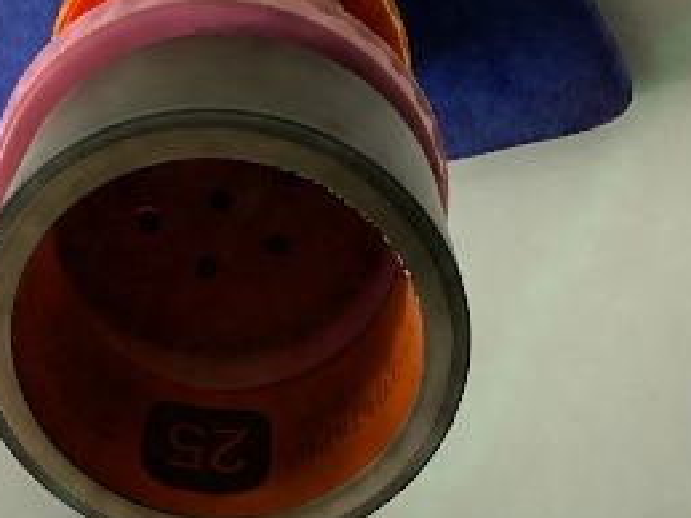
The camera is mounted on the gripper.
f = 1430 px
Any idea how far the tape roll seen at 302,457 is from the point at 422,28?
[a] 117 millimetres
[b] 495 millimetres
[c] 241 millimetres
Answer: a
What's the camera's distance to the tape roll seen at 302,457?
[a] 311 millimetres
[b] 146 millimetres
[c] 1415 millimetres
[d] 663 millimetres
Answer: b
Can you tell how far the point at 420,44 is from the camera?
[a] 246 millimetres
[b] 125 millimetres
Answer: a
